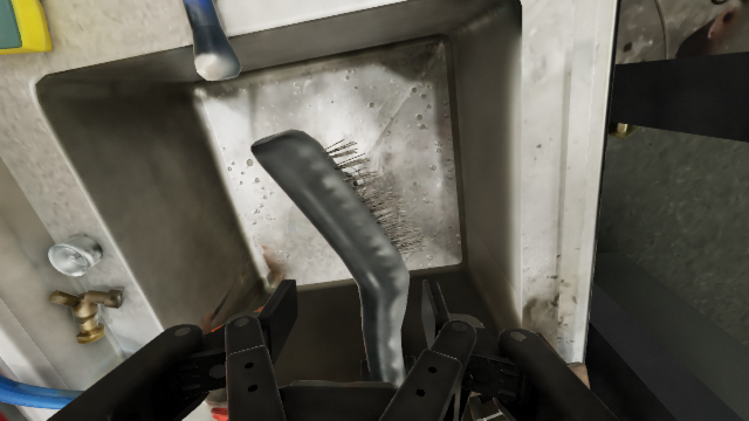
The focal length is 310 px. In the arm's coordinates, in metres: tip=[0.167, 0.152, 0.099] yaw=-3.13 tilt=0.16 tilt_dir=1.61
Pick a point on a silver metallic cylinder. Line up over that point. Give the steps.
Silver metallic cylinder: at (71, 255)
Where the gripper would land: (360, 287)
Offset right in the picture ≈ -0.355 m
Offset up in the picture ≈ -0.086 m (measured in the arm's xy plane; from this camera angle, the point appears above the landing spot)
Picture right, in the arm's axes = (cos(yaw), sin(yaw)) = (cos(-3.13), sin(-3.13)) = (-1.000, -0.012)
Picture up, in the arm's axes = (-sin(yaw), cos(yaw)) = (0.012, -1.000)
Move = offset right * picture right + offset up * picture up = -0.355 * (-1.000, -0.012) + (-0.086) * (0.012, -1.000) = (0.354, 0.090) m
New position = tip + move = (0.167, 0.152) + (0.354, 0.090) = (0.521, 0.242) m
Distance to move = sqrt(0.354^2 + 0.090^2) = 0.365 m
Already lined up (within 0.02 m)? 0.365 >= 0.02, so no
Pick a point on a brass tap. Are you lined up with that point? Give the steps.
Brass tap: at (91, 328)
Where the gripper would land: (360, 287)
Offset right in the picture ≈ -0.361 m
Offset up in the picture ≈ -0.191 m
Picture right, in the arm's axes = (cos(yaw), sin(yaw)) = (cos(-3.13), sin(-3.13)) = (-1.000, -0.012)
Picture up, in the arm's axes = (-sin(yaw), cos(yaw)) = (0.012, -1.000)
Move = offset right * picture right + offset up * picture up = -0.361 * (-1.000, -0.012) + (-0.191) * (0.012, -1.000) = (0.359, 0.195) m
New position = tip + move = (0.167, 0.152) + (0.359, 0.195) = (0.526, 0.347) m
Distance to move = sqrt(0.359^2 + 0.195^2) = 0.409 m
Lined up (within 0.02 m)? 0.409 >= 0.02, so no
